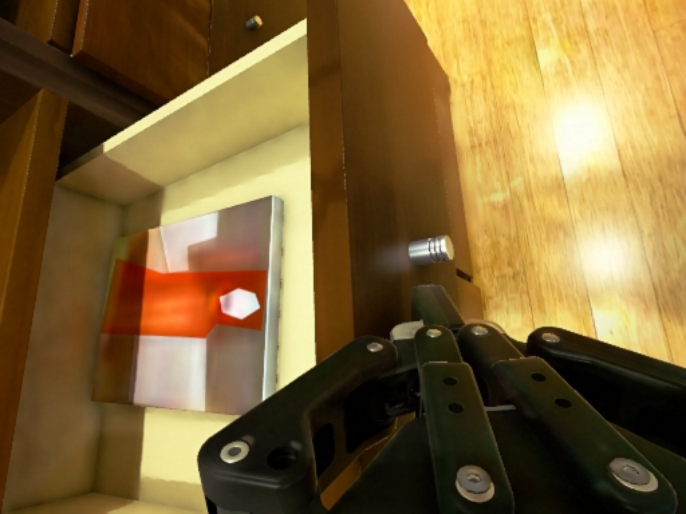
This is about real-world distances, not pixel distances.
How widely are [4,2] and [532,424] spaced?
60.9 centimetres

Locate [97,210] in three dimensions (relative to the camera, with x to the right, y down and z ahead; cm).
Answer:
(-25.2, -4.7, 43.0)

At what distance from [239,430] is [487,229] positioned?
47.82 inches

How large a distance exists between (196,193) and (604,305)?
1.01m

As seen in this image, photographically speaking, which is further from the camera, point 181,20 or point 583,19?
point 583,19

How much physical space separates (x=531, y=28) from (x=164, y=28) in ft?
4.05

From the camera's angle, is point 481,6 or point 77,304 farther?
point 481,6

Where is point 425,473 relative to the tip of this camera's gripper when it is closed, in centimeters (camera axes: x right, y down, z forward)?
(-1.8, 1.9, -9.2)

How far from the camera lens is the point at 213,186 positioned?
0.38m

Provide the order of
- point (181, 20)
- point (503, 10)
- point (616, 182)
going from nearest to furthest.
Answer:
point (181, 20), point (616, 182), point (503, 10)

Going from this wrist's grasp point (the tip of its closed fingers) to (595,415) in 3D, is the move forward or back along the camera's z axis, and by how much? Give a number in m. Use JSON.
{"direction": "back", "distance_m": 0.088}

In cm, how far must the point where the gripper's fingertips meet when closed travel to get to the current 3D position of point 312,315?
12.9

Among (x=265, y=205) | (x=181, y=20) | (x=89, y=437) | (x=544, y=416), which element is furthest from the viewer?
(x=181, y=20)

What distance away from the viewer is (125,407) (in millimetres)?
378

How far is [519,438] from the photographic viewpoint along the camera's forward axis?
84 millimetres

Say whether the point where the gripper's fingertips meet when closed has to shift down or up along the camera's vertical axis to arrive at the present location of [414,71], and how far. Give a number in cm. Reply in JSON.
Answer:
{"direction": "up", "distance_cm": 13.3}

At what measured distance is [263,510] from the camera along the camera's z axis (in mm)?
76

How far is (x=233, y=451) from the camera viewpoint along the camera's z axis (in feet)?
0.27

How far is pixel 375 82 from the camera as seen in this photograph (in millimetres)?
198

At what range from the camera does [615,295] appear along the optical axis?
1.01 m

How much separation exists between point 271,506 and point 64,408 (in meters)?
0.39

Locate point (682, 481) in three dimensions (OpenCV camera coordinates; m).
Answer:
(0.059, 0.039, 0.073)

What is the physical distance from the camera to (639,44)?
3.592ft

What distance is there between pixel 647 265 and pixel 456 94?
75.4cm

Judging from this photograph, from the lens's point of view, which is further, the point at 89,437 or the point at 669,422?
the point at 89,437

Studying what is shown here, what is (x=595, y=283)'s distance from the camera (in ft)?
3.40

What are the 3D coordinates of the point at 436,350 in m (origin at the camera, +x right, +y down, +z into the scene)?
(0.025, 0.025, 0.113)
